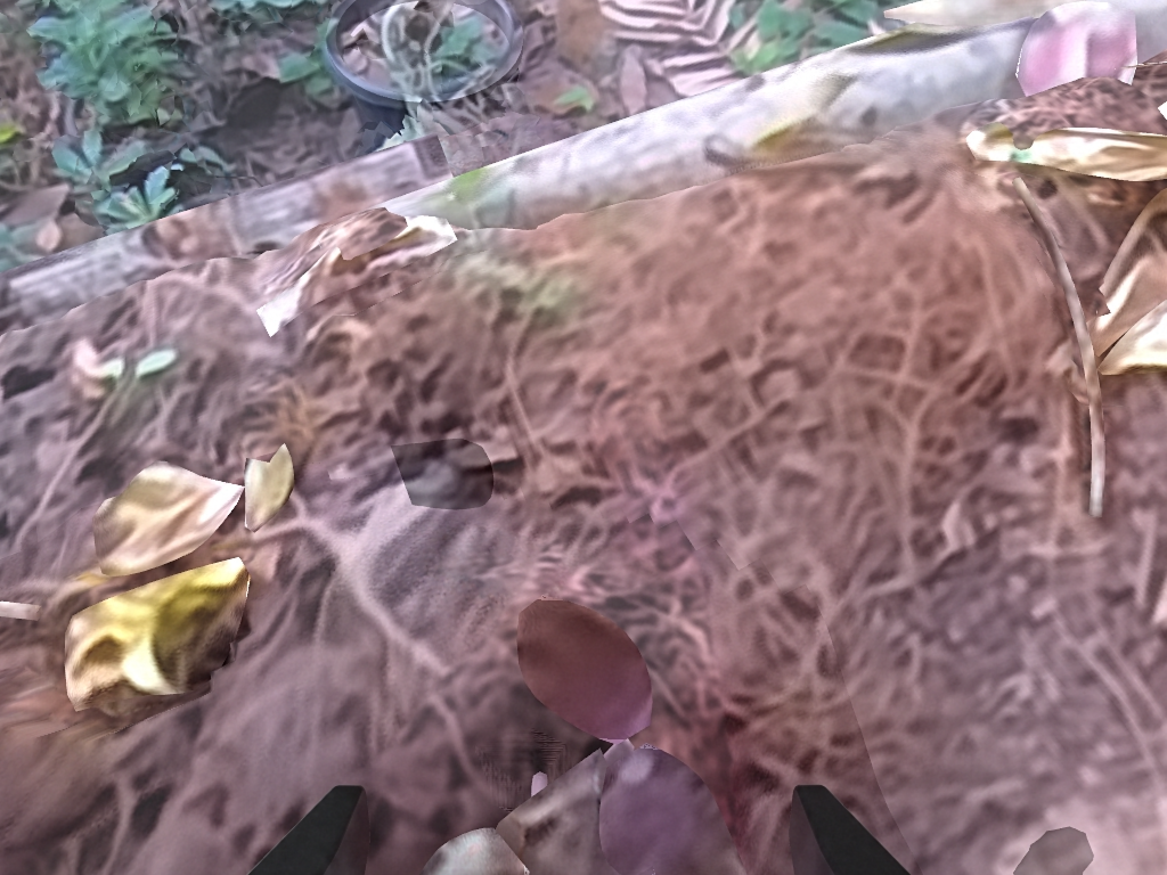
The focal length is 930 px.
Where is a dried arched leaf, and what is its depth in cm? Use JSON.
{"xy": [316, 289], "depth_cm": 26.7}
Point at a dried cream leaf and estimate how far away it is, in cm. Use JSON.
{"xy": [182, 498], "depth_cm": 23.5}
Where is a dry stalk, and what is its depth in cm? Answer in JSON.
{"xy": [1095, 393], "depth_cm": 23.5}
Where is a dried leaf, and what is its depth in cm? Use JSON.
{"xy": [1098, 145], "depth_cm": 28.3}
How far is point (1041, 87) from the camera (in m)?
0.31
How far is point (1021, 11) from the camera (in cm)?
33.3
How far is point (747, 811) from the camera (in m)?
0.18
